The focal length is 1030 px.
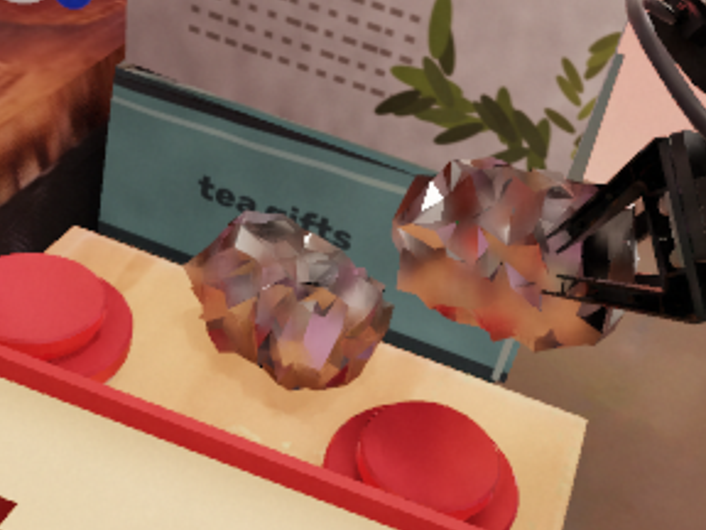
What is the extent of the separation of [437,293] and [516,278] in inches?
1.52

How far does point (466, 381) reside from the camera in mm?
578

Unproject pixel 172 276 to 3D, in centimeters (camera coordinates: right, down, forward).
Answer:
(-10.2, 0.6, 60.4)

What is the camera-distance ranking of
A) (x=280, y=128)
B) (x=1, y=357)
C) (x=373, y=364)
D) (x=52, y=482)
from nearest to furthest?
(x=52, y=482) → (x=1, y=357) → (x=373, y=364) → (x=280, y=128)

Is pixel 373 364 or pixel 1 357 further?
pixel 373 364

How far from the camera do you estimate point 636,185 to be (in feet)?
1.177

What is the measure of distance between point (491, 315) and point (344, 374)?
0.463ft

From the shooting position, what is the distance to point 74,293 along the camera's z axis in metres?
0.525

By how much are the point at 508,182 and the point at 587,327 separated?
67 mm

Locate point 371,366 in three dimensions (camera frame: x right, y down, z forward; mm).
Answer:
(11, 56, 574)

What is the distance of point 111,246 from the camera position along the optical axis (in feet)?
2.016

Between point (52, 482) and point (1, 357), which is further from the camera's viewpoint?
point (1, 357)

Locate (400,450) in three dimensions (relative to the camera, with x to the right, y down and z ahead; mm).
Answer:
(23, 85, 482)

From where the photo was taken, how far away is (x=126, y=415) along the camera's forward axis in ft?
1.464

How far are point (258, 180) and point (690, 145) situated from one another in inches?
15.88

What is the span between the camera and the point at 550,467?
1.764ft

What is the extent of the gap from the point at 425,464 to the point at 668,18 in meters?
0.232

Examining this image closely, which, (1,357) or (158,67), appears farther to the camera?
(158,67)

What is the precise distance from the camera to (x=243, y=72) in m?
0.679

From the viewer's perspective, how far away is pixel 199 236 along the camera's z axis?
749 mm

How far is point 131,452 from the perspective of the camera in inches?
17.27

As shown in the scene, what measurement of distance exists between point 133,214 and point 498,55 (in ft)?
0.974

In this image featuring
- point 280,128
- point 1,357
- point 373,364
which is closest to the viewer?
point 1,357
